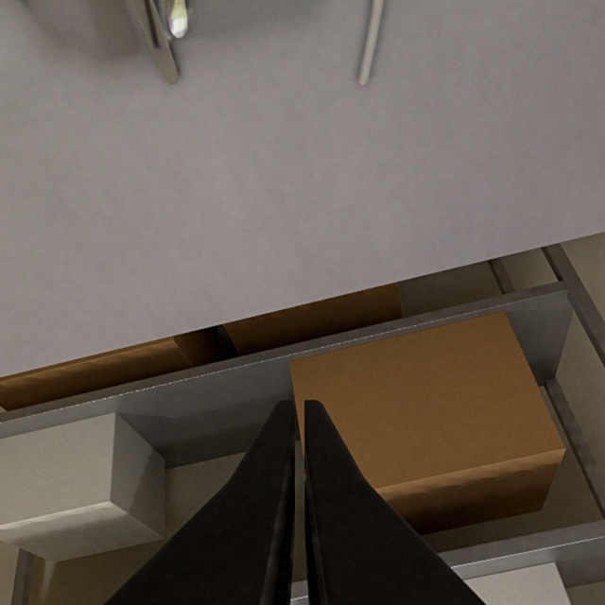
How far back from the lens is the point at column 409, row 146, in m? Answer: Approx. 0.539 m.
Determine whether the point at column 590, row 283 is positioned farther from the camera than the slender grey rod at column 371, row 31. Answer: Yes.
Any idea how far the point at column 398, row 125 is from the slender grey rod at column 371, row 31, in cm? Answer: Approx. 9.7 cm.
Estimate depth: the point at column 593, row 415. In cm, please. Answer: Approx. 142.2 cm.
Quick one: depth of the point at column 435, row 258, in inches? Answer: Approx. 26.4 in.
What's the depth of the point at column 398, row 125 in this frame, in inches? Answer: Approx. 20.4 in.
